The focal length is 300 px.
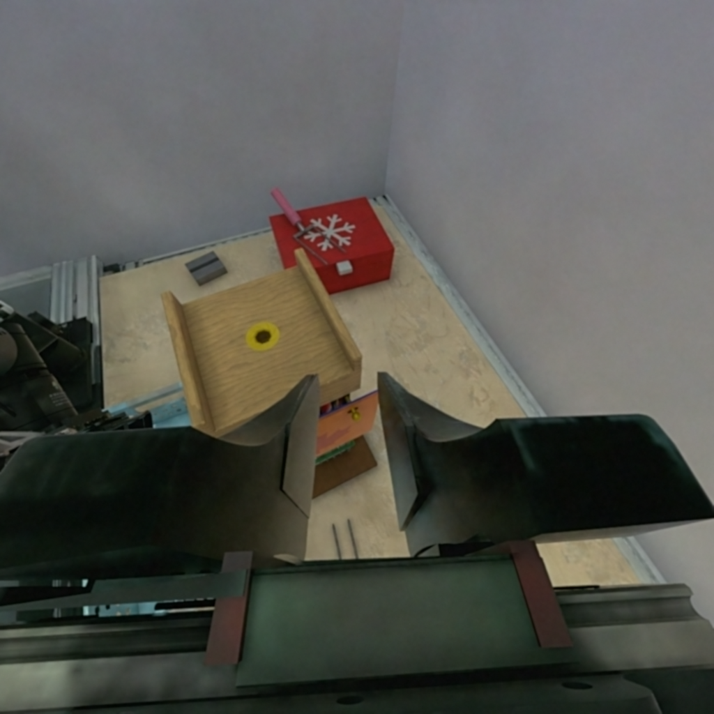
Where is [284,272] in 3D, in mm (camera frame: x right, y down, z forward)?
(-60, -69, 245)

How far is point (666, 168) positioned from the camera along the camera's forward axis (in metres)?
0.29

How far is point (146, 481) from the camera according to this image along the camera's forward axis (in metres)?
0.03

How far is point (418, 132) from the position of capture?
63.0cm

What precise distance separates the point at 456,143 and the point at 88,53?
60.2 cm

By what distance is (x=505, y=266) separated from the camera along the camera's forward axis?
1.744 ft

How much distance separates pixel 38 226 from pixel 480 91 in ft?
2.87

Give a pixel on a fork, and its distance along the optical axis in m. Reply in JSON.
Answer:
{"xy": [279, 194], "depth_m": 0.596}

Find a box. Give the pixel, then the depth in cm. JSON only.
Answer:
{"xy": [360, 239], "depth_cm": 61.6}

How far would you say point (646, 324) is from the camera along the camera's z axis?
35.7 centimetres

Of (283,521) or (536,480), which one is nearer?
(536,480)

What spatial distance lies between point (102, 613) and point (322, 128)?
901 mm

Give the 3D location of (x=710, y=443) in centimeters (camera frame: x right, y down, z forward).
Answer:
(40.1, 9.8, 33.8)

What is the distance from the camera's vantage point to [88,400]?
1.740ft

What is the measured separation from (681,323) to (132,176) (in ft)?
3.02

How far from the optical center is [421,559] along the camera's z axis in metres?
0.03

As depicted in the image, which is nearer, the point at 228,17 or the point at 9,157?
the point at 228,17

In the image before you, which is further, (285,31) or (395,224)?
(395,224)

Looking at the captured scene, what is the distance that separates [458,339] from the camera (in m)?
0.62
